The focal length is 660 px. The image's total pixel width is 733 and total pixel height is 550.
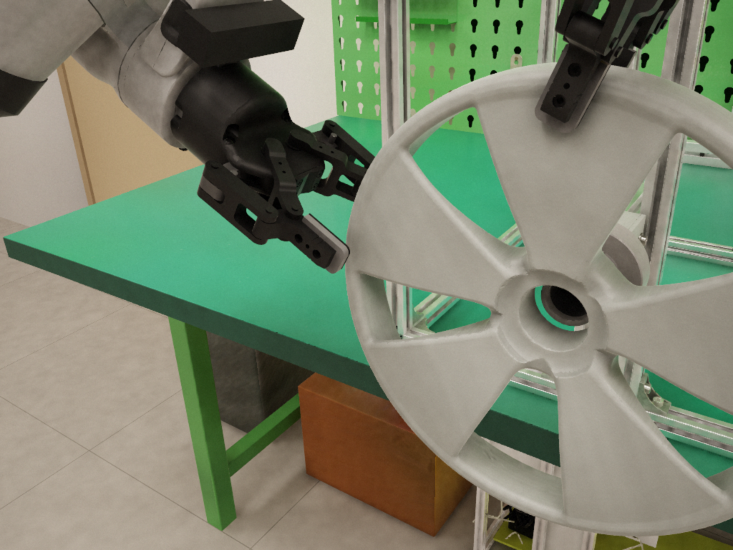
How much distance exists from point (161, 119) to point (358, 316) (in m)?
0.196

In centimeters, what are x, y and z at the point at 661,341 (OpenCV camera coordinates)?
(15.6, 3.5, 34.8)

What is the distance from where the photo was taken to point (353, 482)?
5.187ft

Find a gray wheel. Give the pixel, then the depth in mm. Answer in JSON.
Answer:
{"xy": [456, 253], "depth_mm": 402}

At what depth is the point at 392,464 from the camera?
1472 mm

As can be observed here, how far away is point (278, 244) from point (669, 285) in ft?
2.223

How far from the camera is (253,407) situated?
5.757ft

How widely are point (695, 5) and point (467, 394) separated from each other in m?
0.292

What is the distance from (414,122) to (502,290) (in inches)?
4.49

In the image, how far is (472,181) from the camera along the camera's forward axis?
117.5 cm

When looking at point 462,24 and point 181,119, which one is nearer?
point 181,119

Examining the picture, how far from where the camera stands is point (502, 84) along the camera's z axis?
34.2cm

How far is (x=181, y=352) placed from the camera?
1324 mm

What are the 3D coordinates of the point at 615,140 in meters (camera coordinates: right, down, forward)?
(0.120, -0.065, 0.319)

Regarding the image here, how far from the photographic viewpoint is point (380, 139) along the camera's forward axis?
1456 mm

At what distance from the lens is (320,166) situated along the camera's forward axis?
0.471 metres

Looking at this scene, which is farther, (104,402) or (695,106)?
(104,402)

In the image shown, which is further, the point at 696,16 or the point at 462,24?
the point at 462,24
